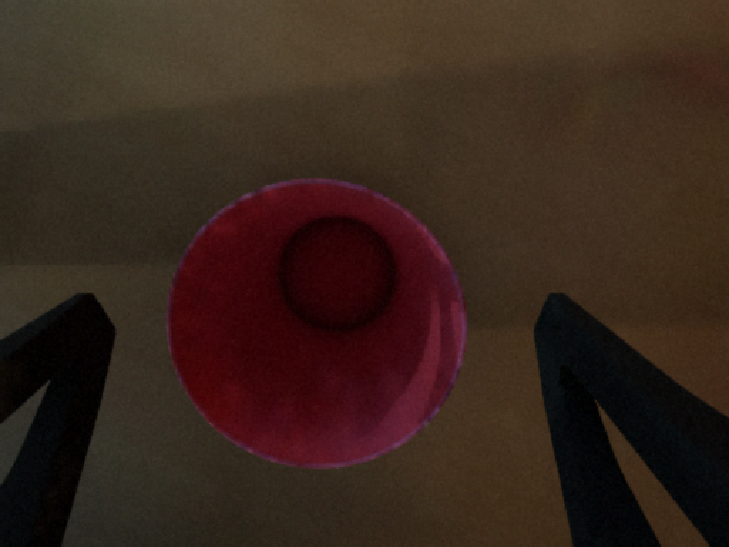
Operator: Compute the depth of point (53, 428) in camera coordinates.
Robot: 9 cm.
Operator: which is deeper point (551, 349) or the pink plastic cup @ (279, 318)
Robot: The pink plastic cup @ (279, 318).
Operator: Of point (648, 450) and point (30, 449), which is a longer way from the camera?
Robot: Point (30, 449).
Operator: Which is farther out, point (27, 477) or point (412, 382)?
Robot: Point (412, 382).
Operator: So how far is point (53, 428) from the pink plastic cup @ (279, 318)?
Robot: 10 cm.
